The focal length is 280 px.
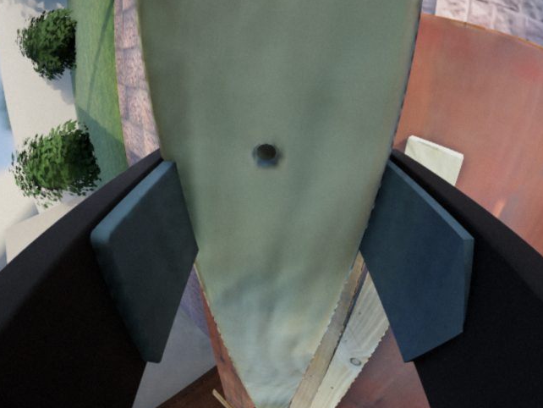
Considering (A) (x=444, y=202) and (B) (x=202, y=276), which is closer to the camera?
(A) (x=444, y=202)

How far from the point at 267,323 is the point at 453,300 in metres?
0.090

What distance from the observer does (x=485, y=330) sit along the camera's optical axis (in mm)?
26

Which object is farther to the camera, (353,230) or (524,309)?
(353,230)

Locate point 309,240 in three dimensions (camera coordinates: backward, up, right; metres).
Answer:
(-0.073, -0.010, 0.010)

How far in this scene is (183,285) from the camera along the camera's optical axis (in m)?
0.061

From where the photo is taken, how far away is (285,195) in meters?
0.063

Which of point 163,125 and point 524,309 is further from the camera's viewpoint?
point 163,125

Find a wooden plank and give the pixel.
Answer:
(278, 190)

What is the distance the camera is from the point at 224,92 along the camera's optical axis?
0.047 m

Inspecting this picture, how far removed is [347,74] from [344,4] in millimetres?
12

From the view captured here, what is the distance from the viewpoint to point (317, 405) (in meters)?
0.537

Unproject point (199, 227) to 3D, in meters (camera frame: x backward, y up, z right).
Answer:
(-0.070, -0.006, -0.018)

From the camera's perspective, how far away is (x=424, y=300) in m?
0.040

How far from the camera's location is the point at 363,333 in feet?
1.129

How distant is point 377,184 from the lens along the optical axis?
0.060m

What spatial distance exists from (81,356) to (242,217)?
0.047 m

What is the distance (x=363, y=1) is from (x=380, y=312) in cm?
34.2
